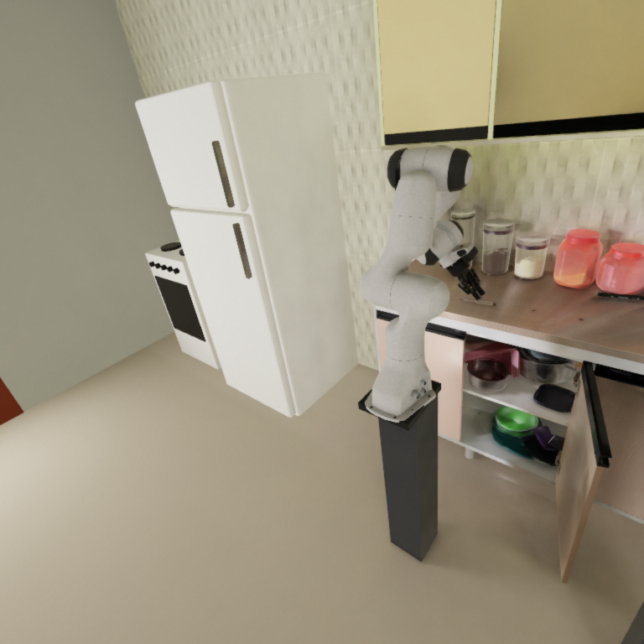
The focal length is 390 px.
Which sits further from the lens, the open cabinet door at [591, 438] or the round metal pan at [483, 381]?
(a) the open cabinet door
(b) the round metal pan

b

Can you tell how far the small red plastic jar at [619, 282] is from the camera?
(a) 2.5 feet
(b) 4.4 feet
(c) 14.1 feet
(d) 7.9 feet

b

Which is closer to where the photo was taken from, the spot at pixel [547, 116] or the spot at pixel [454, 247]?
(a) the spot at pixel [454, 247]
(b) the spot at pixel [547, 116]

b

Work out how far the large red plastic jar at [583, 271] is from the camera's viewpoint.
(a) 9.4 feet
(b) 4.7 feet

b

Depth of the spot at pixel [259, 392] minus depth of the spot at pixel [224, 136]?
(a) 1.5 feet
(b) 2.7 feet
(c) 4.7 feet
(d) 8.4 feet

b

